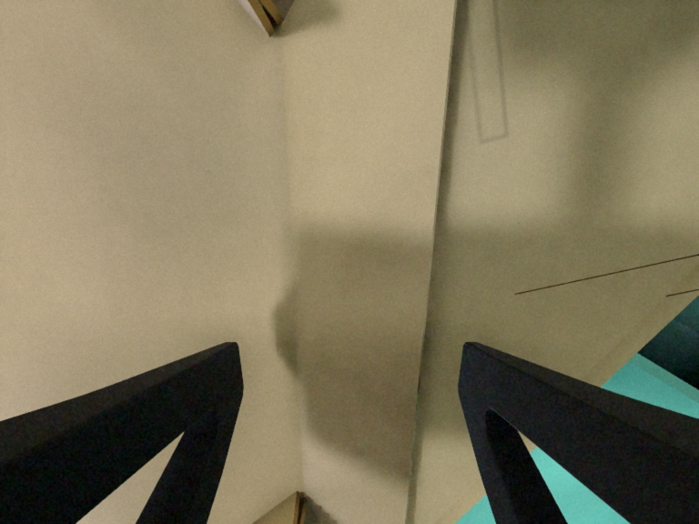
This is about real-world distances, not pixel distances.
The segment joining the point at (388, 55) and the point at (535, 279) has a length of 2.7 inches.
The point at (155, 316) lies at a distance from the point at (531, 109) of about 4.4 inches.
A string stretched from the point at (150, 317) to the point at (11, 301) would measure 1.5 inches.
